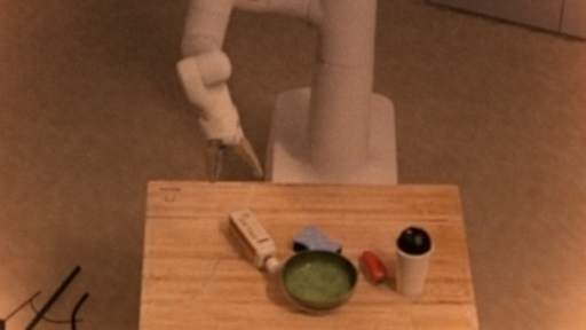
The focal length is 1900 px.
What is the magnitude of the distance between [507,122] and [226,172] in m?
0.920

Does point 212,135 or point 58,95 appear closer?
point 212,135

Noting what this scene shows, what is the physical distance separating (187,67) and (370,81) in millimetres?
847

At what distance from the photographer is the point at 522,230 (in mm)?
5547

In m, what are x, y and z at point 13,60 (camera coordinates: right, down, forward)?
(-0.900, -0.337, 6.122)

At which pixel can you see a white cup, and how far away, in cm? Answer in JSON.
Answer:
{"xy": [410, 273], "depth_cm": 456.0}

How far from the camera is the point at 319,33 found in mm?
4989

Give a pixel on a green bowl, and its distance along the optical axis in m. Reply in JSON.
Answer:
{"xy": [302, 283], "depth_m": 4.615}

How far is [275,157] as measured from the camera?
208.68 inches

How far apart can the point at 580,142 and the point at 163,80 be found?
52.37 inches

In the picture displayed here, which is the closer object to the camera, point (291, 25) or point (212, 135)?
point (212, 135)

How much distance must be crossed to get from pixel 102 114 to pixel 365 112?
112.3 cm

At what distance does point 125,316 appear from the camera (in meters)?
5.202

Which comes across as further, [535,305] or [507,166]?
[507,166]

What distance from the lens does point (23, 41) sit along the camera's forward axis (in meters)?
6.204

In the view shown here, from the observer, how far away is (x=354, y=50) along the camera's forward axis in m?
4.962

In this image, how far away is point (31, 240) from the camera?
5.437 metres

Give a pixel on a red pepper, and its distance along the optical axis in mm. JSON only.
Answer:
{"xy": [370, 261], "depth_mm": 4657}

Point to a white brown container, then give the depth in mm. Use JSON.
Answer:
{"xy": [247, 224], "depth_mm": 4718}

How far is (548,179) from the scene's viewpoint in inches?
225.97

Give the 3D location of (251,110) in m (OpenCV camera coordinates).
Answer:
(-0.131, -0.170, 5.956)
